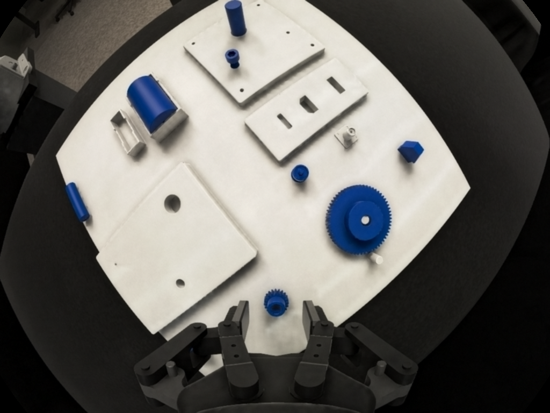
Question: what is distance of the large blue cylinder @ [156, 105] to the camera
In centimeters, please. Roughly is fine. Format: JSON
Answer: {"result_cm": 16}

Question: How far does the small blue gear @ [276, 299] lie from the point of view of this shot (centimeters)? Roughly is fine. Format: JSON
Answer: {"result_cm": 18}

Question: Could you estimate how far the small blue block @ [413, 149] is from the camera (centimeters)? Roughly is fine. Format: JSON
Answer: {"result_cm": 17}

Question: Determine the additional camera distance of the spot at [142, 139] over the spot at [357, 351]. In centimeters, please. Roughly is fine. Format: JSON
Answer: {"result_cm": 8}

